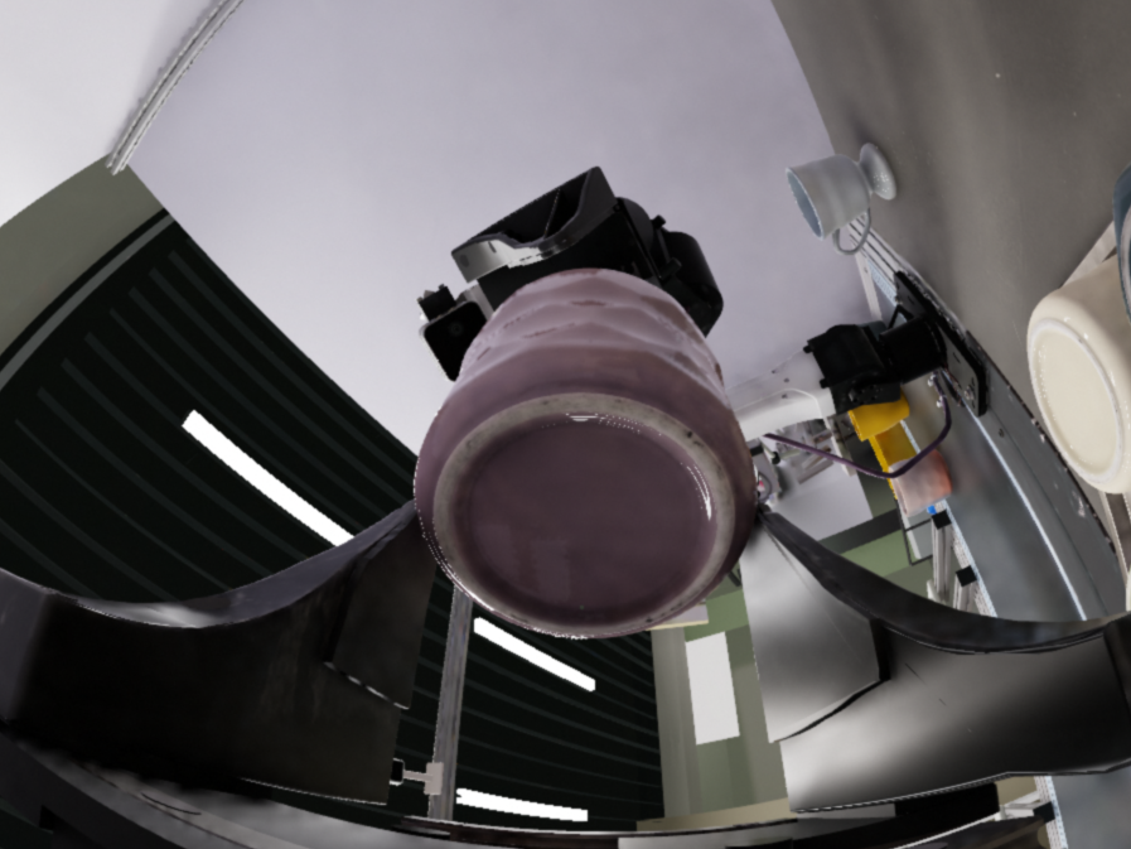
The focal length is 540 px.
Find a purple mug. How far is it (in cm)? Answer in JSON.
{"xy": [647, 466], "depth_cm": 11.6}
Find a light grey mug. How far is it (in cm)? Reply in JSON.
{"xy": [839, 177], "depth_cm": 46.9}
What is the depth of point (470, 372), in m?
0.121
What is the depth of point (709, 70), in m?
0.605
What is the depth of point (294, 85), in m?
0.576
